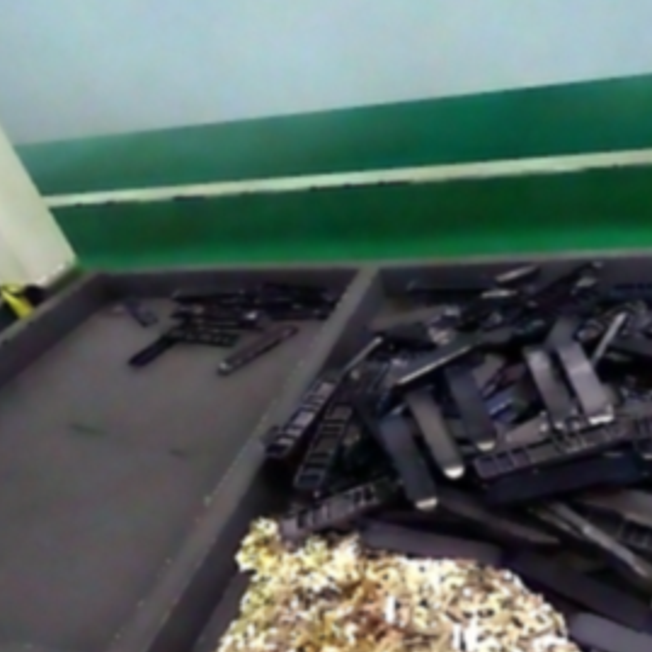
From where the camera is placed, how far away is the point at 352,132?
0.85 m

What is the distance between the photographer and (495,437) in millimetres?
218

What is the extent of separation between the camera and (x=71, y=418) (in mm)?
381

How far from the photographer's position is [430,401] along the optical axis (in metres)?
0.25

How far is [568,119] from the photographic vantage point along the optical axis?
2.279 feet

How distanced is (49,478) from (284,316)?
169 millimetres

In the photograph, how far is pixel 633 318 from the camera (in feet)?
0.93

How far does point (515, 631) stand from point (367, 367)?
0.14 m

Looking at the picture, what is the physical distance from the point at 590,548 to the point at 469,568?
0.04 metres

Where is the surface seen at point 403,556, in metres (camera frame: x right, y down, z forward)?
(0.030, 0.089, 0.209)

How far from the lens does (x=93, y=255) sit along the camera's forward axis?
671 millimetres

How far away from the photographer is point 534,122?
71.5 centimetres

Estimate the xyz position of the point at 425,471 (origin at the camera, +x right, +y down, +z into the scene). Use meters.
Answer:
(0.039, 0.056, 0.211)

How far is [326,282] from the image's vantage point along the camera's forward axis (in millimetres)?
425

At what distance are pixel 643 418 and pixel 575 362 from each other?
4.0 centimetres

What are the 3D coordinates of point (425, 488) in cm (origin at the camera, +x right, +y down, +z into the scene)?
(3.7, 6.0, 20.4)
